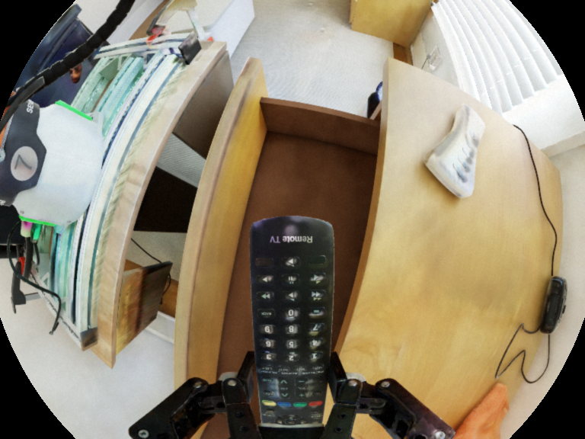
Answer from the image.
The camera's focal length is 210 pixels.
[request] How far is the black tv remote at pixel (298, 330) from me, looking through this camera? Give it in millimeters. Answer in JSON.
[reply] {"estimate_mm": 116}
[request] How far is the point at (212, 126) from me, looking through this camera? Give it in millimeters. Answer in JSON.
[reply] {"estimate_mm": 343}
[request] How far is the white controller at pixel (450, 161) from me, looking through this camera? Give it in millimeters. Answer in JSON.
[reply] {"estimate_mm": 164}
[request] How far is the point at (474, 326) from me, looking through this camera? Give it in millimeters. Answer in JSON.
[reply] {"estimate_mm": 170}
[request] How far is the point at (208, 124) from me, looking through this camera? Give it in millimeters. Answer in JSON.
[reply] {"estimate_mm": 327}
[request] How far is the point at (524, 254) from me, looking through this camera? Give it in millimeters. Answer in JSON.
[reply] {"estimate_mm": 174}
